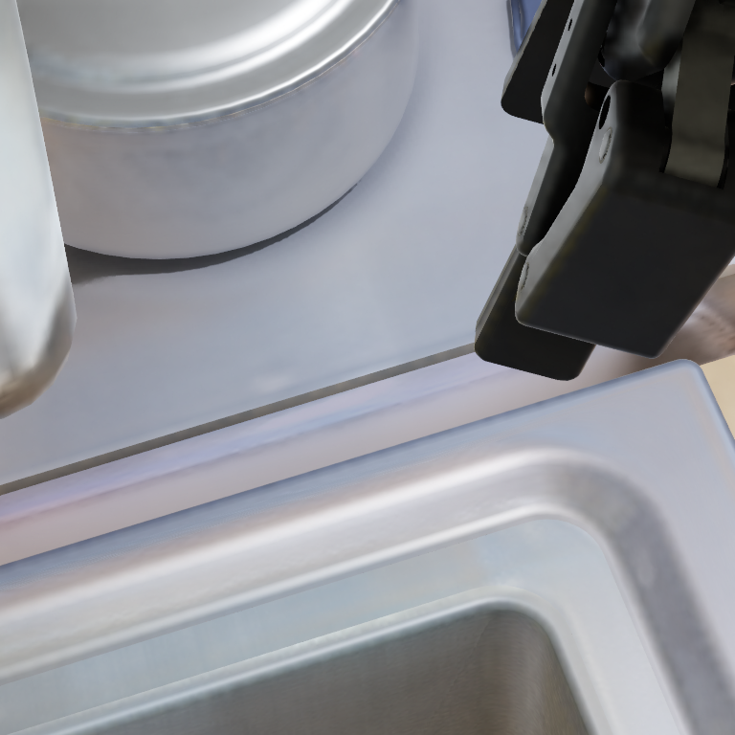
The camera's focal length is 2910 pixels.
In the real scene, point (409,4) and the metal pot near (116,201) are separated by 113 millimeters, point to point.
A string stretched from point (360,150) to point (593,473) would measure 129 millimeters.
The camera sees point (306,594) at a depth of 894 millimeters.
